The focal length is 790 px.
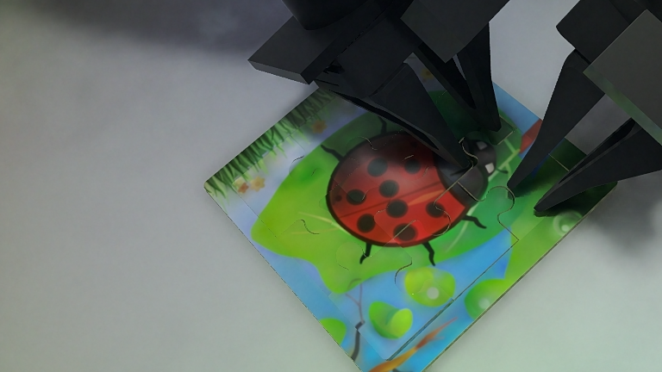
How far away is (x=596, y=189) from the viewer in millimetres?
372

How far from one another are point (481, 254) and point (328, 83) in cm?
10.6

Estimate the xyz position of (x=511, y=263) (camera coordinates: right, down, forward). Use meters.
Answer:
(0.083, 0.035, 0.364)

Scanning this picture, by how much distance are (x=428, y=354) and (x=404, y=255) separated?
0.160 ft

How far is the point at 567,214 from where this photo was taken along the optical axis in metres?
0.37

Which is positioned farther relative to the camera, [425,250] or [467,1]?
[425,250]

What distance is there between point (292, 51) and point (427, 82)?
0.11 meters

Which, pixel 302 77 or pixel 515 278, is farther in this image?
pixel 515 278

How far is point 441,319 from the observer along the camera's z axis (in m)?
0.36

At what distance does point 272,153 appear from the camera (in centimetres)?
41.5

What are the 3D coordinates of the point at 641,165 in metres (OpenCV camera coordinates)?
(0.123, -0.008, 0.313)

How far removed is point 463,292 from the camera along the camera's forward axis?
14.30 inches

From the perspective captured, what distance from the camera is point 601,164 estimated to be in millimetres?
326

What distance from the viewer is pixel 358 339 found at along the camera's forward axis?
361 millimetres

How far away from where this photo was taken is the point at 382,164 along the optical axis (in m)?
0.40

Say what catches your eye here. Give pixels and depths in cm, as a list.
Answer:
- ladybug puzzle board (517, 264): 36.3 cm

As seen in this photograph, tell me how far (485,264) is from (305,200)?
0.312ft

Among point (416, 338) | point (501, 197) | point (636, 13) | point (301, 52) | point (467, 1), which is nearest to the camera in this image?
point (467, 1)
